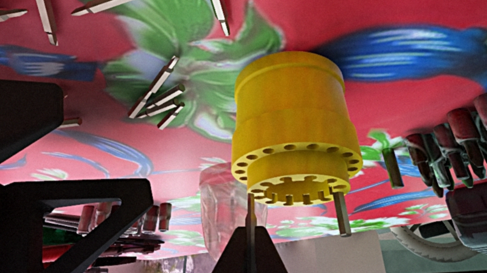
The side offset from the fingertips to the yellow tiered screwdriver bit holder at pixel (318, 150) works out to 2.3 cm to the right.
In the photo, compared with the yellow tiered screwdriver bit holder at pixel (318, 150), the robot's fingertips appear lower.
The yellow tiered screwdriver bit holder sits 10.9 cm from the camera.
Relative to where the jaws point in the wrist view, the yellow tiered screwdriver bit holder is 2.3 cm up.
